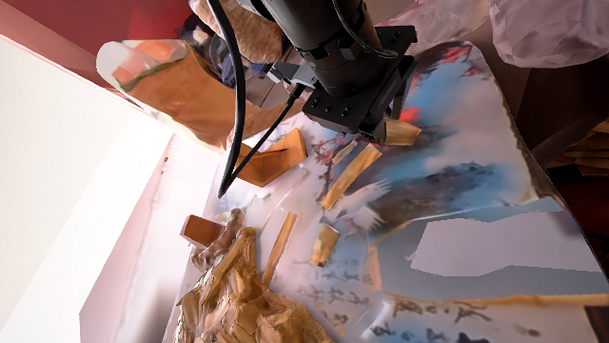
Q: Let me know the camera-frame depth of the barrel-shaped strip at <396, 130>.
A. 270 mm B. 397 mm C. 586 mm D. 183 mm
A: A.
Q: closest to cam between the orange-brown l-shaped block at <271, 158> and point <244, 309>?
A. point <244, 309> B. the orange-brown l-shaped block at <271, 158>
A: A.
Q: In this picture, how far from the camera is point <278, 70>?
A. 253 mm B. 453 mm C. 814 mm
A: A.
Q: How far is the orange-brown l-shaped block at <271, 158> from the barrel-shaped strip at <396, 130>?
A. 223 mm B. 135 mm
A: A.
